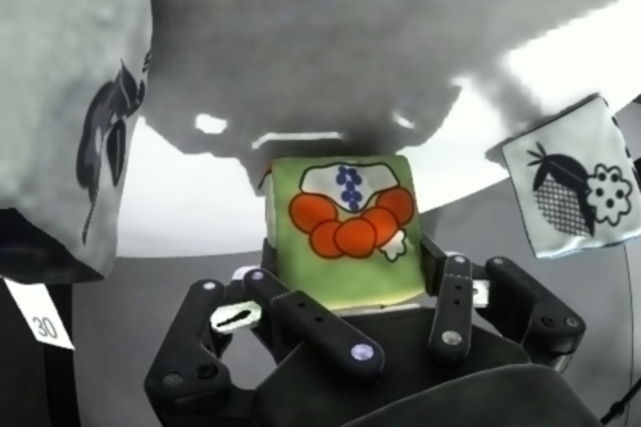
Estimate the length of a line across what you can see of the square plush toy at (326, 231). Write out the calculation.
Real size ≈ 7.8 cm
Edge pixels: (266, 237), (421, 224)
Size in the image = sqrt((421 - 266)^2 + (237 - 224)^2) = 156 px
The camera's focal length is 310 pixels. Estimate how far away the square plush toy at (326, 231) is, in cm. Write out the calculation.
Distance = focal length * real size / size in the image = 310 * 7.8 / 156 = 15.5 cm
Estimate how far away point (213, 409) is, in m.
0.067
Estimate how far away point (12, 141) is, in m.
0.025
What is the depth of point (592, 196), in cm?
11.3
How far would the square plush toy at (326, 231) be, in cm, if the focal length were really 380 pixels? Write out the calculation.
Distance = focal length * real size / size in the image = 380 * 7.8 / 156 = 19.0 cm
